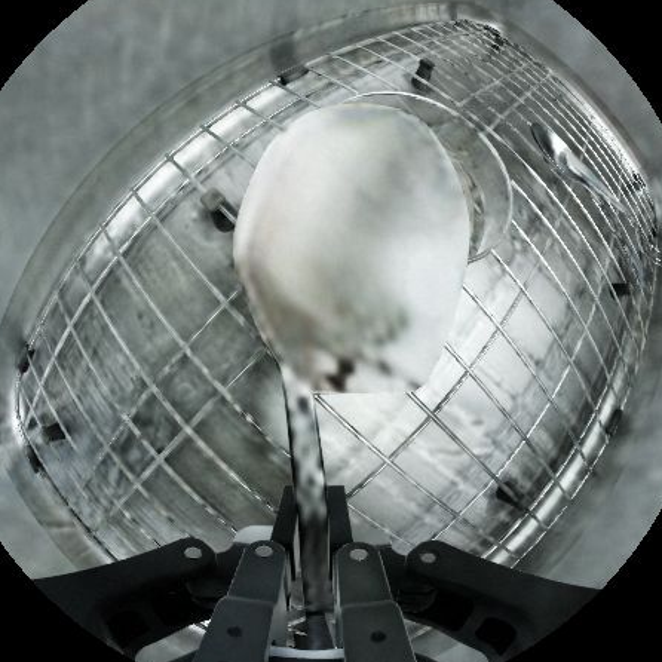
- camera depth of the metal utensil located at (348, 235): 0.093 m
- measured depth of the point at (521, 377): 0.136 m
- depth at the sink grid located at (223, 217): 0.117 m
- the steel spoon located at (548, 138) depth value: 0.115 m
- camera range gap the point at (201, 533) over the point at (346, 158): 0.027 m
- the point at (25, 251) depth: 0.074 m
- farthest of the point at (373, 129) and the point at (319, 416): the point at (319, 416)
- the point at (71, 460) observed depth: 0.111 m
